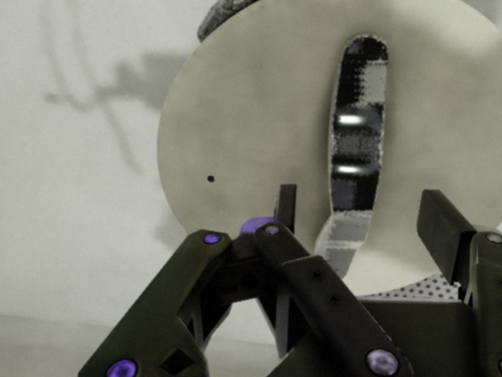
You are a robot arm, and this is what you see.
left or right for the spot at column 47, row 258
Left, that's it.
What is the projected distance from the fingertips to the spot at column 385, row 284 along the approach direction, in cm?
Estimated 5.3 cm.
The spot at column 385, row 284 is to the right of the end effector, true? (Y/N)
Y
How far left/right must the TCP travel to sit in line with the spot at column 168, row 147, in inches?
Something like 3.7 in to the left.
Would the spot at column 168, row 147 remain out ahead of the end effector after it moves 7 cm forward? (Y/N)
N
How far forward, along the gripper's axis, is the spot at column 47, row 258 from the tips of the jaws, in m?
0.189 m in the pointing direction.
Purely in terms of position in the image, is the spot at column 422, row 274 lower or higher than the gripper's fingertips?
In the image, the spot at column 422, row 274 appears lower than the gripper's fingertips.
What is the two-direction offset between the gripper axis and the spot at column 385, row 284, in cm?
Move the gripper 3.4 cm to the right and 9.1 cm down.
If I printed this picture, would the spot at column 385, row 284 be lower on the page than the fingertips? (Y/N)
Y.
